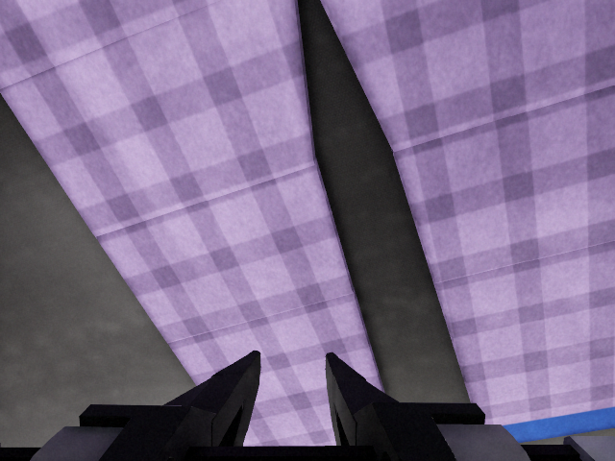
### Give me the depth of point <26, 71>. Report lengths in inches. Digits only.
6.9

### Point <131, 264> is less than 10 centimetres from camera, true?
no

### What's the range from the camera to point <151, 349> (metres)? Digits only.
0.257

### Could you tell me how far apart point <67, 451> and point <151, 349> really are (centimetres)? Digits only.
20.1

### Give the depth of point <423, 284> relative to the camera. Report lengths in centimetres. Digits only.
22.4

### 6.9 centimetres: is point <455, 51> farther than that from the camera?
yes

